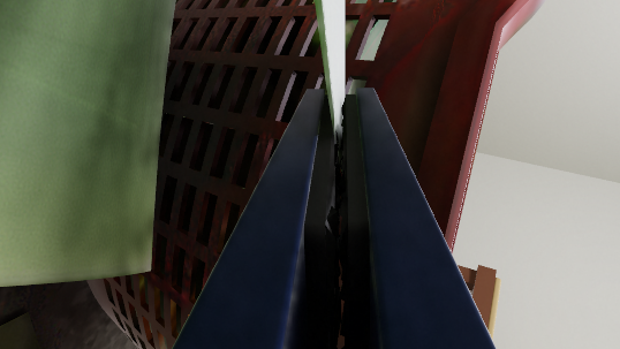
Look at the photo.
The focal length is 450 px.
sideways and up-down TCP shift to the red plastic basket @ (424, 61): 31 mm to the right and 4 mm up
